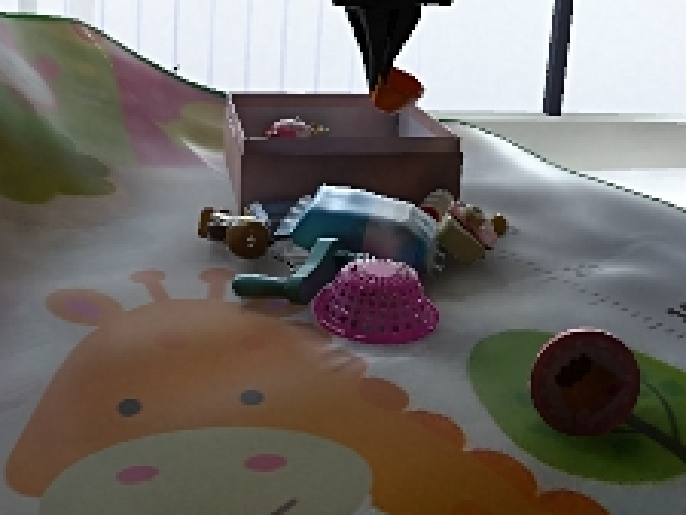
Need depth of the spot at pixel (263,233) from the camera. Round it. Don't use digits. fifty-nine centimetres
Which of the pink toy strainer @ (352,275) and the pink box @ (397,132) is at the front, depth-wise? the pink toy strainer
Using depth, how far is the pink toy strainer @ (352,275) from the pink box @ (397,132)? Round it. Don't use digits. forty-two centimetres
